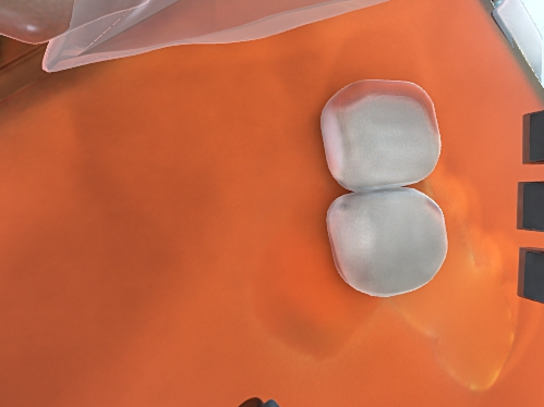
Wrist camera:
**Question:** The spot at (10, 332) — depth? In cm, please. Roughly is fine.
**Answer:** About 22 centimetres

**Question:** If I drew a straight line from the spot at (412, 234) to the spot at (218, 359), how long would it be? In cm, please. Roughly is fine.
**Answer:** About 16 centimetres

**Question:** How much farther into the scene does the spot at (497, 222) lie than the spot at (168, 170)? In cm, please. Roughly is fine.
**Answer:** About 6 centimetres

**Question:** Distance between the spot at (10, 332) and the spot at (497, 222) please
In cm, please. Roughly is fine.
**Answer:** About 38 centimetres

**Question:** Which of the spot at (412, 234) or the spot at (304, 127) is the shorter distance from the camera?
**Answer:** The spot at (412, 234)

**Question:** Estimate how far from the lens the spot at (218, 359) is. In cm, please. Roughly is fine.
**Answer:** About 24 centimetres

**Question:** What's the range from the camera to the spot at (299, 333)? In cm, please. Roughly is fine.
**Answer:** About 26 centimetres

